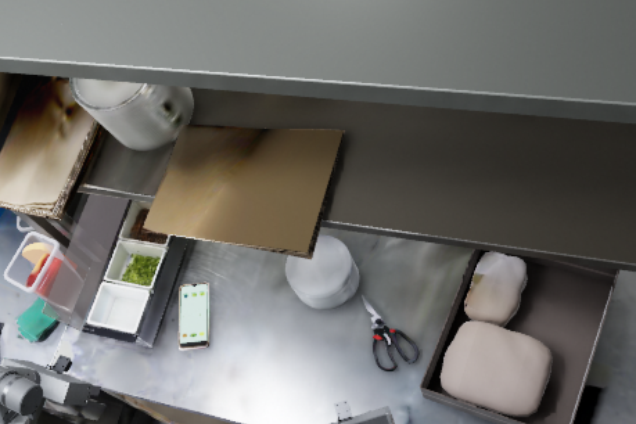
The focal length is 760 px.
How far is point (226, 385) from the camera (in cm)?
172.1
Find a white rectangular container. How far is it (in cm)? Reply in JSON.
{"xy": [111, 309], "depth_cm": 185.0}
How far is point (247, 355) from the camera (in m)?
1.735
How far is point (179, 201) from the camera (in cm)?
137.4
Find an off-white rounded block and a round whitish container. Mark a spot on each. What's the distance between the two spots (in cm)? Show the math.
Off-white rounded block: at (510, 383), depth ~ 148.2 cm
Round whitish container: at (338, 261), depth ~ 166.6 cm
Gap across the image ~ 40.0 cm
Depth gap = 166.6 - 148.2 = 18.4 cm
Total distance = sqrt(gap across the image**2 + depth gap**2) = sqrt(40.0**2 + 18.4**2) = 44.0 cm
